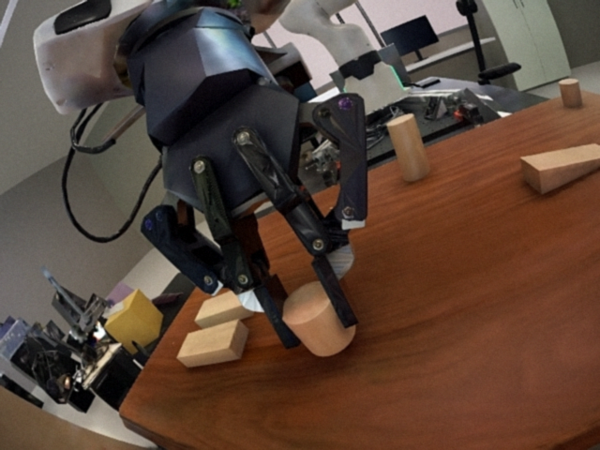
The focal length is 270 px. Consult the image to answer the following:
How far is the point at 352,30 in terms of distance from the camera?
54.3 cm

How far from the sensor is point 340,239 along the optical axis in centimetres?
12.1

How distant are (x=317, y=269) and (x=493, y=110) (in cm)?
44.2

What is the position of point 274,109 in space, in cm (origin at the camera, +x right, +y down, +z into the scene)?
(-1.2, -5.3, 11.8)

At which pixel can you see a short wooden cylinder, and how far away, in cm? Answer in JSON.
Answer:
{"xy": [305, 306], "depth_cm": 12.8}

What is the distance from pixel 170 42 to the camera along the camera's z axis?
0.321 feet

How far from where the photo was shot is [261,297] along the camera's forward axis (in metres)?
0.129

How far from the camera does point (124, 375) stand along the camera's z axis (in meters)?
0.814

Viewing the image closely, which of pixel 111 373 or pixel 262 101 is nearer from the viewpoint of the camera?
pixel 262 101

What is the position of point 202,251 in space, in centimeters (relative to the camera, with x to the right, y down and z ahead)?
(-5.7, 1.6, 15.2)

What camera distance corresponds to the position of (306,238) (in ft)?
0.388

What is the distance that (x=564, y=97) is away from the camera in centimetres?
18.8

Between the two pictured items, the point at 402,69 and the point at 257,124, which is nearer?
the point at 257,124

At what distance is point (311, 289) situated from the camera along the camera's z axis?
0.449 feet

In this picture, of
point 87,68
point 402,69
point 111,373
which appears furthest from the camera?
point 402,69

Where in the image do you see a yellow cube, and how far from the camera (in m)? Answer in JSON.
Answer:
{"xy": [130, 318], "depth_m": 0.955}

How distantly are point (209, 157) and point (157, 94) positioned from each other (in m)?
0.040

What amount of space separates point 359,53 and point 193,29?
607 millimetres

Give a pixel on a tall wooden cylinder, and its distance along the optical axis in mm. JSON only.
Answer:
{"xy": [403, 139], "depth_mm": 247}

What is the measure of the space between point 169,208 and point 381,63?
66.8 centimetres

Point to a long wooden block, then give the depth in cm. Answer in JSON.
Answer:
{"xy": [559, 164], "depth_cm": 12.6}
